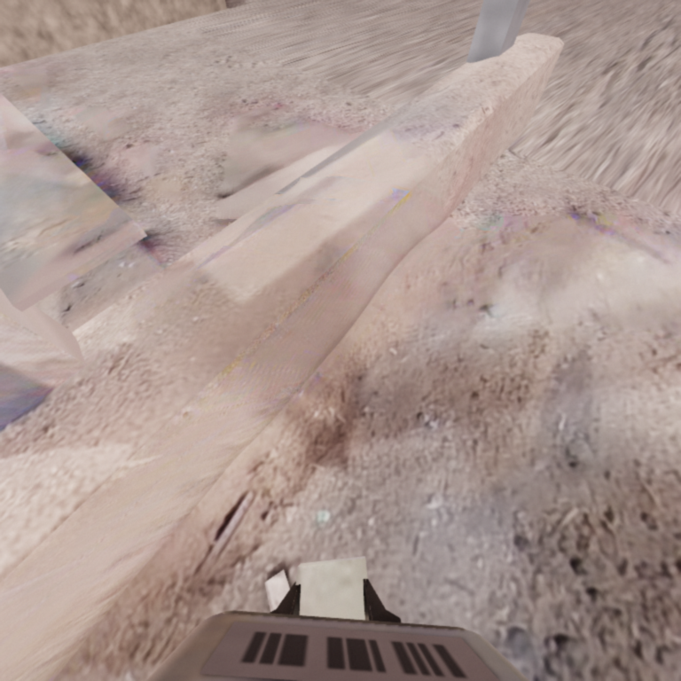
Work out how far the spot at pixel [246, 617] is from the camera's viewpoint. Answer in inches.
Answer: 1.5 inches or so.
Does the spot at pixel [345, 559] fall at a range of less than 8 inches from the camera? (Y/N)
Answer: Y
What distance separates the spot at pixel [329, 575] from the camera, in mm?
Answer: Roughly 143 millimeters from the viewpoint.
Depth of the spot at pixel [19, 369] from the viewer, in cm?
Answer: I'd estimate 14.3 centimeters.
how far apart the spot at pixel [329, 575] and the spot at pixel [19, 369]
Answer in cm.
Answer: Roughly 18.5 centimeters.
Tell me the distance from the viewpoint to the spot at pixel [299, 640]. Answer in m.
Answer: 0.032 meters from the camera.
